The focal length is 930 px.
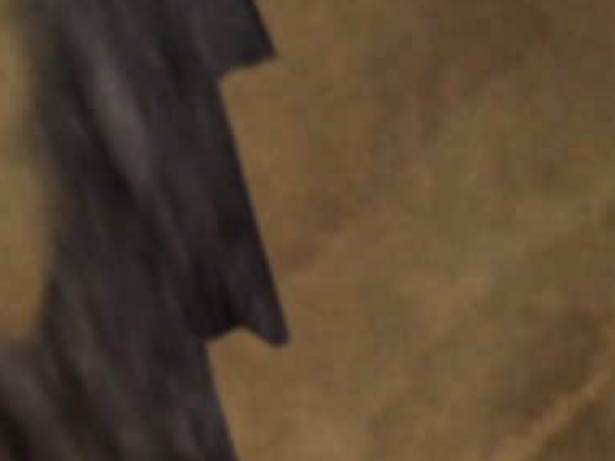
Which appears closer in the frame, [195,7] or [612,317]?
[195,7]

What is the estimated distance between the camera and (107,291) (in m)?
0.123

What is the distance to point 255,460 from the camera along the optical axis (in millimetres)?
132

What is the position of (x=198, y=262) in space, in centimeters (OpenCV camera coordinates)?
(-1.5, 0.4, 12.4)

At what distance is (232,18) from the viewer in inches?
4.64

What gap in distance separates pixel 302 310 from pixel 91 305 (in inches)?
1.13

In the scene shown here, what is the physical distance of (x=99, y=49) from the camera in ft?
0.379

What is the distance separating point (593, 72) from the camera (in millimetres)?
128

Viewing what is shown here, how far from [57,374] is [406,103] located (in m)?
0.059

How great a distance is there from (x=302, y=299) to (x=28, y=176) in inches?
1.58

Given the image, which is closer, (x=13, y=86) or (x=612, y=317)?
(x=13, y=86)

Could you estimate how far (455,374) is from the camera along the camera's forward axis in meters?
0.134

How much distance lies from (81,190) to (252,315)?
0.029 meters

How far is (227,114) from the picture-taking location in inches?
4.74

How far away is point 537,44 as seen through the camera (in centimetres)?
12.6

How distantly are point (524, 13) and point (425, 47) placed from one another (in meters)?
0.014

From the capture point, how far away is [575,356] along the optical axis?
0.450ft

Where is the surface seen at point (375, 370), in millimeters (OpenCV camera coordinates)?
(10, 20, 132)

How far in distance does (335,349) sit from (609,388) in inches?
1.63

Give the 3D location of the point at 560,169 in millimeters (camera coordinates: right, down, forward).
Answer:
(34, -8, 130)
